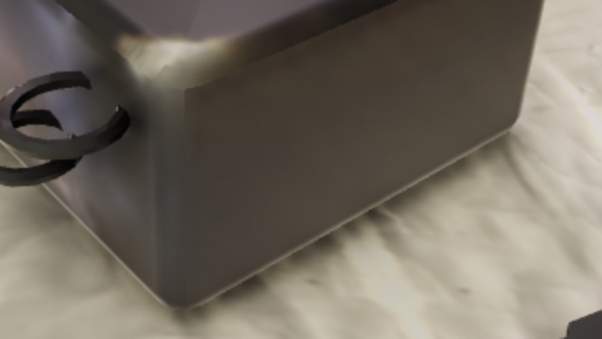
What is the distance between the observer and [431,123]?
23.0cm

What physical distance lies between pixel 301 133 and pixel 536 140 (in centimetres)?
7.8

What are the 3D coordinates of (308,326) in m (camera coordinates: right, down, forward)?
(0.001, 0.029, 0.214)

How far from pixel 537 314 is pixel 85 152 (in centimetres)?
9.1

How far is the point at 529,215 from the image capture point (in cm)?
24.0

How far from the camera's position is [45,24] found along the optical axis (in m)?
0.201

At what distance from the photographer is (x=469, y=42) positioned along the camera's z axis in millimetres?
223

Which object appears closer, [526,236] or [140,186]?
[140,186]

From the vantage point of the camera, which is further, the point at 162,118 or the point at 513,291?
the point at 513,291

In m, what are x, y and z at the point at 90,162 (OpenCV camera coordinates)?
(-0.037, -0.001, 0.210)

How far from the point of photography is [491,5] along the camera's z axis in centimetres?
22.1

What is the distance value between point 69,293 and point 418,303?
64mm

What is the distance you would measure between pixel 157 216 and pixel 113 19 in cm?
3.4

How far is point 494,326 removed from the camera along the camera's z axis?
216 mm

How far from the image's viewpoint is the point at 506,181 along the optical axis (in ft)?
0.814

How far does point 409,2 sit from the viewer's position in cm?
20.4
